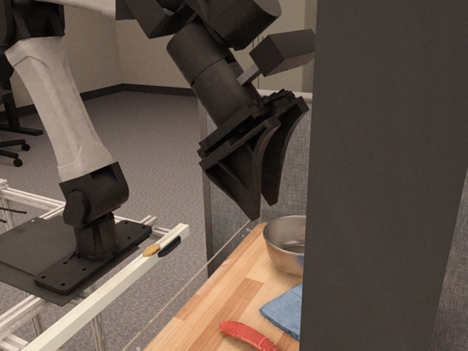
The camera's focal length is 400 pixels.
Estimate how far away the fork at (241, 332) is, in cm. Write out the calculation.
Actual size ≈ 8.1 cm
Opposite edges: (220, 322), (278, 349)
Apparent size = √((278 − 220)² + (349 − 322)²) = 64 px
Distance from the camera = focal length × actual size ÷ apparent size = 400 × 8.1 ÷ 64 = 50.6 cm
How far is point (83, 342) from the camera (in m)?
1.30
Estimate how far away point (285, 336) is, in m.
0.50
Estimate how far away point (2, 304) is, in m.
1.47
